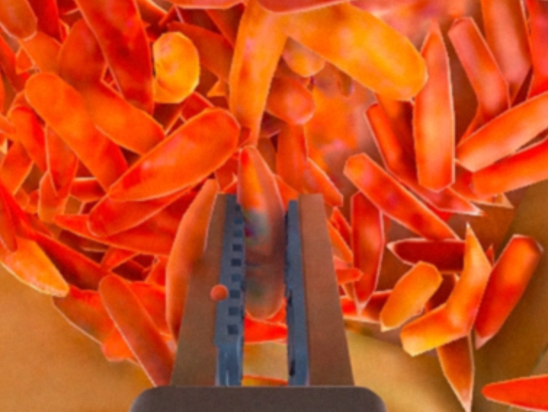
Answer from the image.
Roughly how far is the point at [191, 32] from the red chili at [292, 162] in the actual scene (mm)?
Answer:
45 mm or so.
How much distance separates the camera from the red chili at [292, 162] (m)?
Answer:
It's 0.155 m away.
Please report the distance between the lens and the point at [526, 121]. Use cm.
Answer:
The camera is 13.2 cm from the point at [526, 121].
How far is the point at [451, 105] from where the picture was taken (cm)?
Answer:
14.8 cm, roughly.
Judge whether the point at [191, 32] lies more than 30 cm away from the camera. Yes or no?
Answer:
no
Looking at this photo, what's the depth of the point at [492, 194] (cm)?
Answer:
I'd say 14.8 cm.
